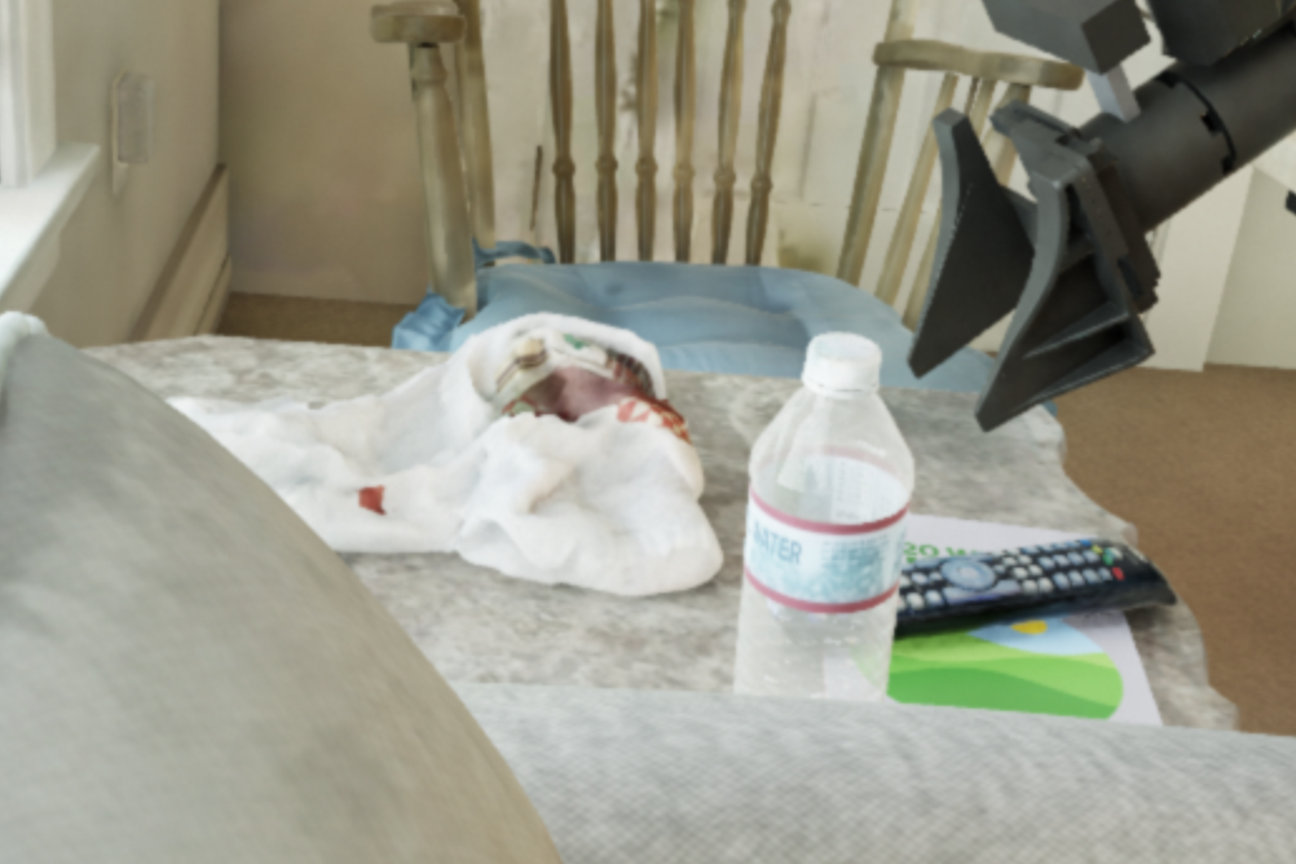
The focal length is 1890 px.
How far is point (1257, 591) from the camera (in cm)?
222.5
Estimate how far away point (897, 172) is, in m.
2.722
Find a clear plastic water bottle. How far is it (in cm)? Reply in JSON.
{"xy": [817, 531], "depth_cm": 71.9}
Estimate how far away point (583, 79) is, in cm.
265.2
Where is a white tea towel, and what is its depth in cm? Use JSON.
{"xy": [538, 450], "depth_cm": 96.0}
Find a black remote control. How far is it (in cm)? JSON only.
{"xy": [993, 604], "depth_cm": 89.7}
